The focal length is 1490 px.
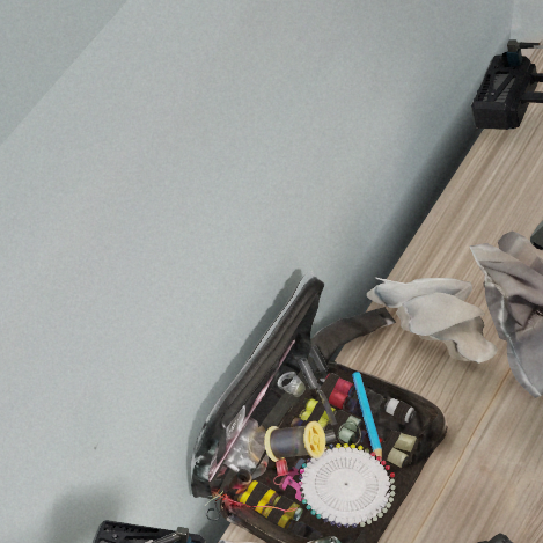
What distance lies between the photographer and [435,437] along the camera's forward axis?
1.334 meters

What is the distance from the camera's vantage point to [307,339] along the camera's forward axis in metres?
1.378

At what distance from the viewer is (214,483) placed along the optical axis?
4.283ft

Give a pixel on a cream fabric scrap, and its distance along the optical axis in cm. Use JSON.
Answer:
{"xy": [463, 321], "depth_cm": 140.7}

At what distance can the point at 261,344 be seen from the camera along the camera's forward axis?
1.241m

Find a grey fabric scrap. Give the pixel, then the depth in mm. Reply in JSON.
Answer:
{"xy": [522, 288], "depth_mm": 1377}

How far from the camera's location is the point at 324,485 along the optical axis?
128.4cm

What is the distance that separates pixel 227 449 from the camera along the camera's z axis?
4.305ft

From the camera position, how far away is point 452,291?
55.72 inches

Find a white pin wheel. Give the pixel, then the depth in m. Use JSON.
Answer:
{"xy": [354, 489], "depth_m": 1.283}

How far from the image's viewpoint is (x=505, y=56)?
1.243 m
